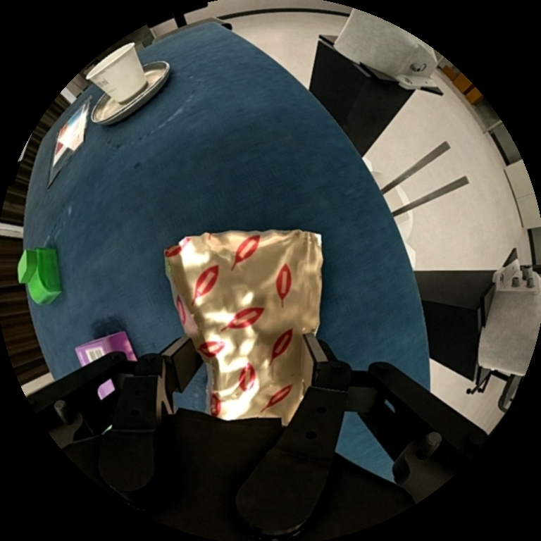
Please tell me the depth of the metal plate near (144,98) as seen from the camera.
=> Somewhere near 12.9 cm.
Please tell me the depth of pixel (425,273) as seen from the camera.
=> Somewhere near 36.8 cm.
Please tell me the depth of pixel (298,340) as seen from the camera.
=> Somewhere near 10.1 cm.
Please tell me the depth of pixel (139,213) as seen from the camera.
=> Somewhere near 14.2 cm.
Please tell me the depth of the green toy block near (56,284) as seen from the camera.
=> Somewhere near 13.3 cm.
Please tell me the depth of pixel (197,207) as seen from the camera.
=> Somewhere near 14.1 cm.
